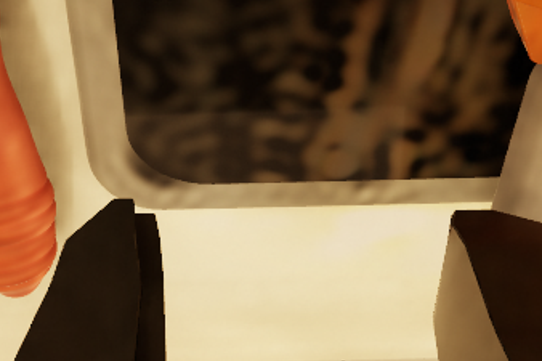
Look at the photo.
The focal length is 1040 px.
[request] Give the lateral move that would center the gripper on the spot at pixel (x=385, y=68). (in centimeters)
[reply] 1.8 right
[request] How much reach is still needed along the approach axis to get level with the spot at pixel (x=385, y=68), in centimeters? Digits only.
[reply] 4.5
